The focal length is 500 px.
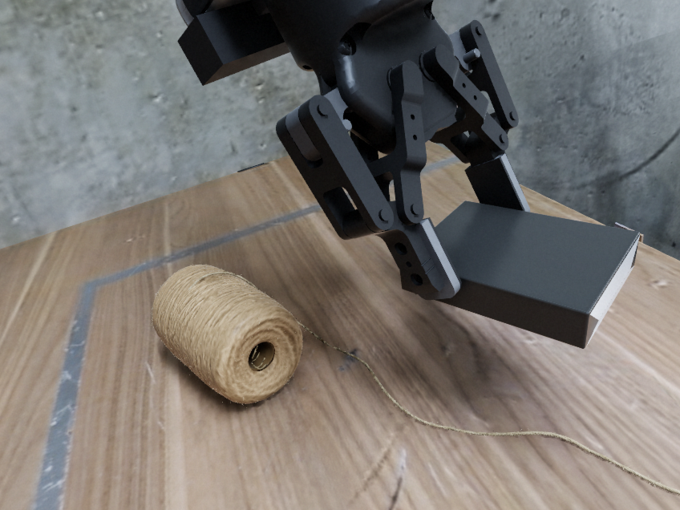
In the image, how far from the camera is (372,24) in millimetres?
205

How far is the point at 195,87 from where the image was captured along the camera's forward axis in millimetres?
709

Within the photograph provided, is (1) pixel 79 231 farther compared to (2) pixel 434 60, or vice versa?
(1) pixel 79 231

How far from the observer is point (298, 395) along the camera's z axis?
0.340 metres

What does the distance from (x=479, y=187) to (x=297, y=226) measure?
0.313 metres

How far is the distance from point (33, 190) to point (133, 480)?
549 mm

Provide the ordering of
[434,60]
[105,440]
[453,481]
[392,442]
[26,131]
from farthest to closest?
[26,131], [105,440], [392,442], [453,481], [434,60]

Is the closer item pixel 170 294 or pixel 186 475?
pixel 186 475

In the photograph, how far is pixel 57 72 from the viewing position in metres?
0.645

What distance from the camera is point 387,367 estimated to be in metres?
0.347

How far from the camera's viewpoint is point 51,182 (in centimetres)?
69.9

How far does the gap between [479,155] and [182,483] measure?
0.838ft

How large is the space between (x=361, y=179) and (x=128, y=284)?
16.19 inches

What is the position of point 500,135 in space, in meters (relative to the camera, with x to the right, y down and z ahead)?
(0.082, -0.061, 0.263)

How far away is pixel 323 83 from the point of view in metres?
0.216

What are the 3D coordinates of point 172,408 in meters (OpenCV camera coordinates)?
(-0.120, 0.110, 0.354)

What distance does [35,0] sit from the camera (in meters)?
0.605

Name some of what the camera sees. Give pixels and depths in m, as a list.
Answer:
- black flat box (534, 274): 0.222 m
- brown twine (200, 333): 0.318 m
